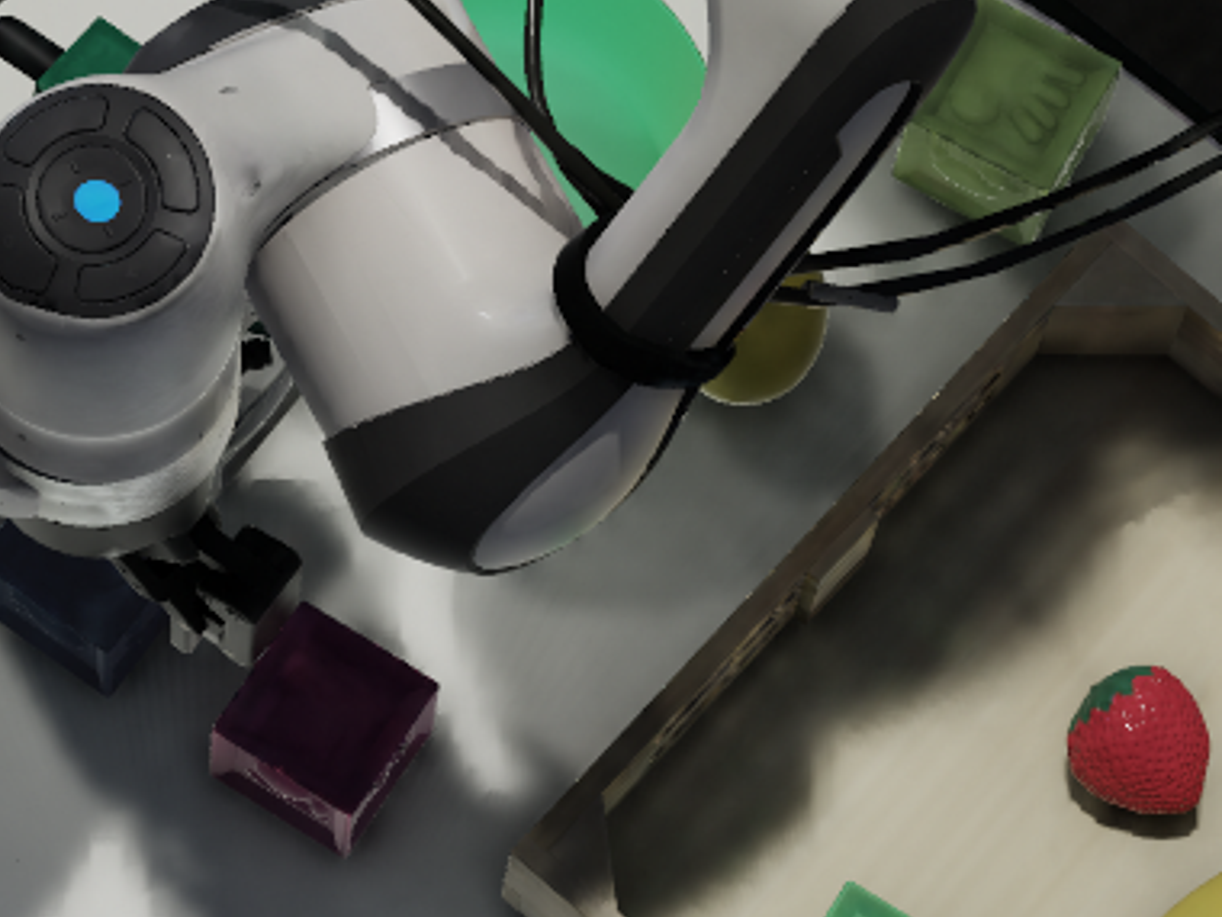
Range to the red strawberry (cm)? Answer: about 248 centimeters
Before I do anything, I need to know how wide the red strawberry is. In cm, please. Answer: about 5 centimeters
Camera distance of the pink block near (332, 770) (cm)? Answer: about 246 centimeters
